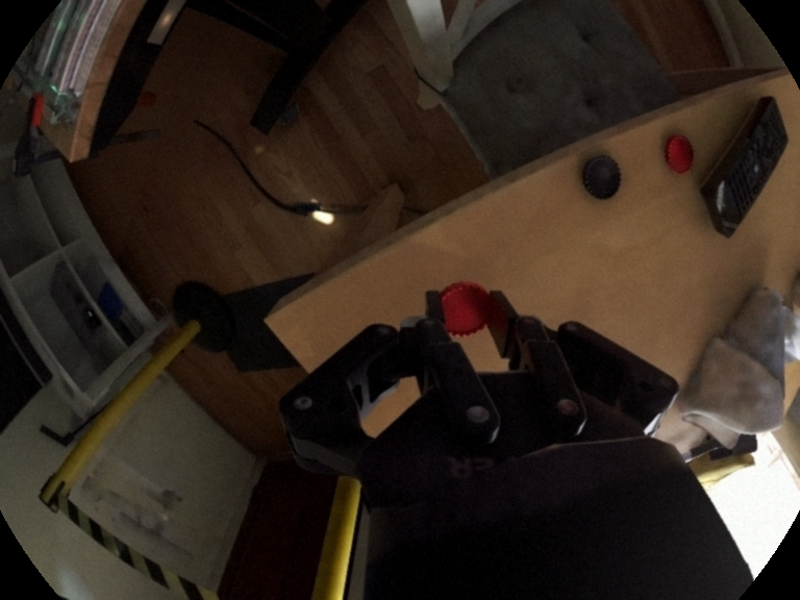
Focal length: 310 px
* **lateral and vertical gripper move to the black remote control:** 23 cm to the right / 10 cm up
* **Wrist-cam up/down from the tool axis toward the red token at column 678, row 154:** up
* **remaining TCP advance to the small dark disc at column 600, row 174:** 4 cm
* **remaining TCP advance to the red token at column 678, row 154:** 4 cm
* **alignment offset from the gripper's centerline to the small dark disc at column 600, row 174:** 10 cm to the right / 8 cm up
